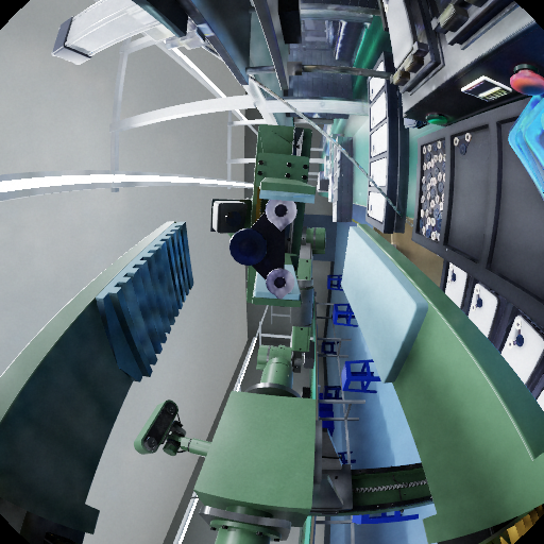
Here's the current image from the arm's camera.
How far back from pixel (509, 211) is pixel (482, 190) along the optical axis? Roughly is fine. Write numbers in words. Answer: Two inches.
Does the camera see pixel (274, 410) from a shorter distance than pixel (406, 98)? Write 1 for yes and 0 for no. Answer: 0
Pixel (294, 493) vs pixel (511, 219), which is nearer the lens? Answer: Pixel (511, 219).
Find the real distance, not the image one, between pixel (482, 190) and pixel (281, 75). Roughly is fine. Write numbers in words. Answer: Twelve inches.
